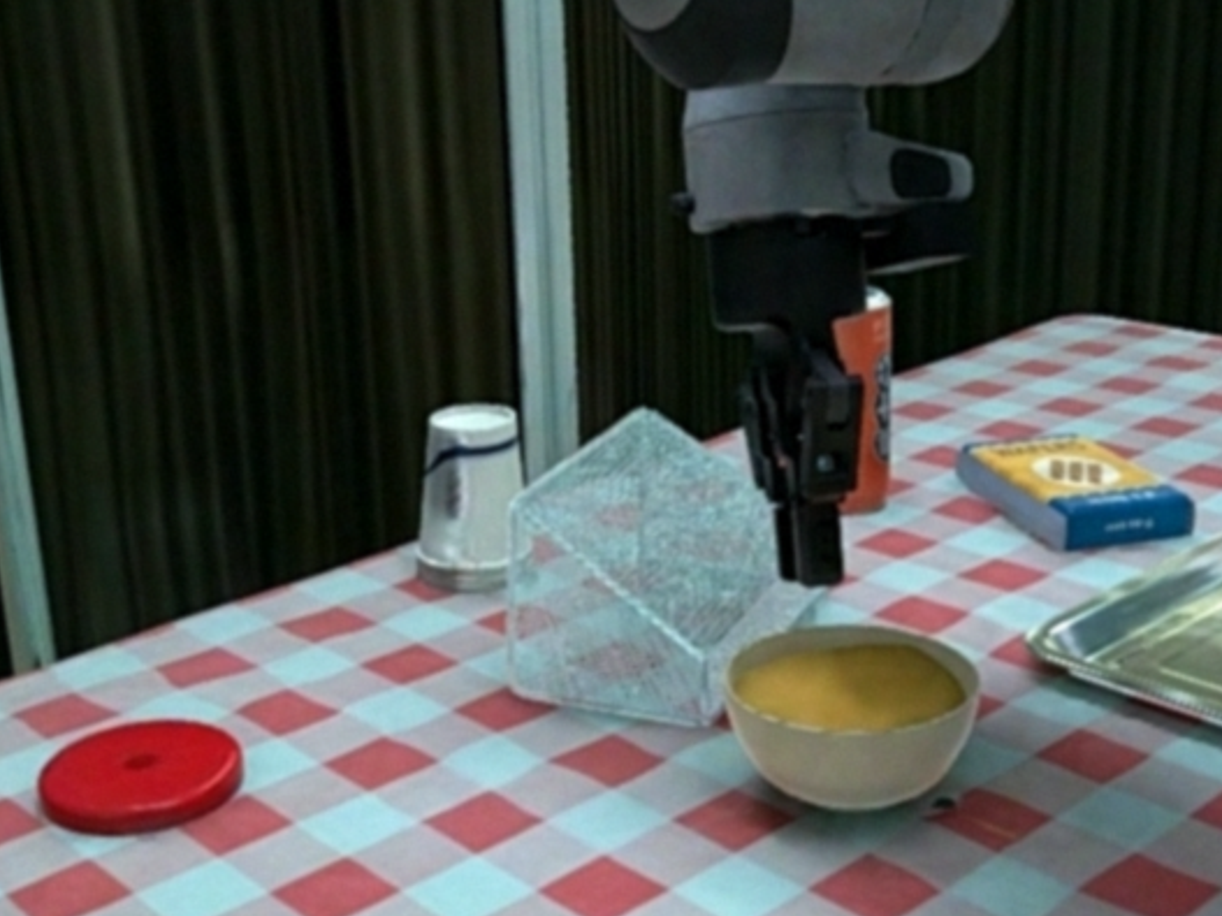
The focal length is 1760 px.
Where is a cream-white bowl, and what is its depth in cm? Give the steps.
Location: (833, 757)
Endpoints: (730, 717), (973, 717)
Apparent span = 973 − 730 = 243 px
Actual span ≈ 10.7 cm
Depth = focal length × actual span ÷ apparent span = 1760 × 10.7 ÷ 243 = 77.5 cm
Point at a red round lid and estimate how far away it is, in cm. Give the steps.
Location: (202, 766)
Endpoints: (37, 795), (243, 761)
Apparent span = √((243 − 37)² + (795 − 761)²) = 209 px
Actual span ≈ 9.6 cm
Depth = focal length × actual span ÷ apparent span = 1760 × 9.6 ÷ 209 = 80.8 cm
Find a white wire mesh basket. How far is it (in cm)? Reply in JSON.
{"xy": [782, 587], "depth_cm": 98.3}
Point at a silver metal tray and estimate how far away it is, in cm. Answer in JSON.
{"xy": [1172, 645], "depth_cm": 95.3}
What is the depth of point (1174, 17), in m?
1.85
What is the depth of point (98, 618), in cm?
121.6
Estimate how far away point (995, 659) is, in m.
0.95
